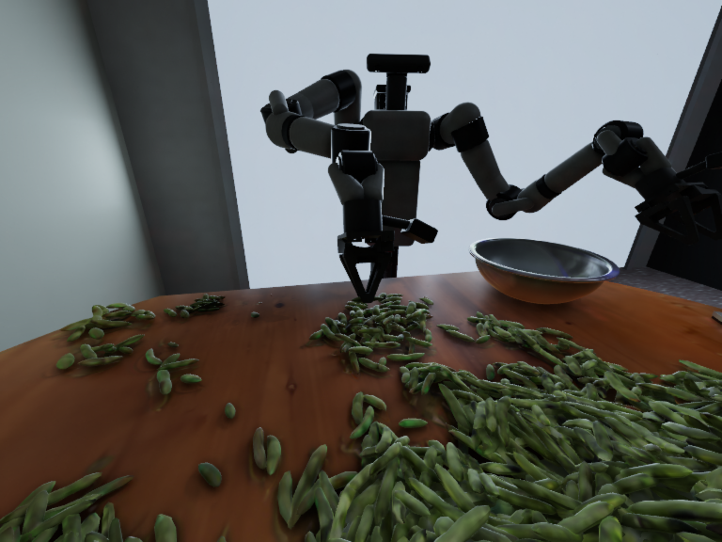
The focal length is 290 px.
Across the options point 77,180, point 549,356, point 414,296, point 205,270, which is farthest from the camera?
point 205,270

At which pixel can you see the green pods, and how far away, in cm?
(102, 311), 45.8 cm

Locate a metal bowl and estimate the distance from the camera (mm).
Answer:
(547,277), 449 mm

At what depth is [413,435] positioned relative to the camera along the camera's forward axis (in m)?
0.28

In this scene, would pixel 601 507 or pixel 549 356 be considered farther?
pixel 549 356

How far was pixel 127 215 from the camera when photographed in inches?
64.38

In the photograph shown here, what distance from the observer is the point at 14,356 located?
37.6 centimetres

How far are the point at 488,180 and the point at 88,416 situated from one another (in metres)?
0.92

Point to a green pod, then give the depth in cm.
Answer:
[271, 451], 25.0 cm

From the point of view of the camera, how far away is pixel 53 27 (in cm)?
120.5

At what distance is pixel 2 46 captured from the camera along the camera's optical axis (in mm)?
983

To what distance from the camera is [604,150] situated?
0.58 m

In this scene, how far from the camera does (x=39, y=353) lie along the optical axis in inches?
15.04

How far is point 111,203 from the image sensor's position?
4.927 ft

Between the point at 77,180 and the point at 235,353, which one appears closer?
the point at 235,353

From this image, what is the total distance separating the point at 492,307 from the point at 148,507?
50.5 cm

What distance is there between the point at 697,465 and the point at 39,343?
705mm

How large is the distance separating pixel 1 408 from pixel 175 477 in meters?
0.23

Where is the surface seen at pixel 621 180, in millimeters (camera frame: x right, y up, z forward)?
(525, 183, 578)

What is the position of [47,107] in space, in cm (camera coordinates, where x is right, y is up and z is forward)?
(-125.3, 65.2, 114.8)
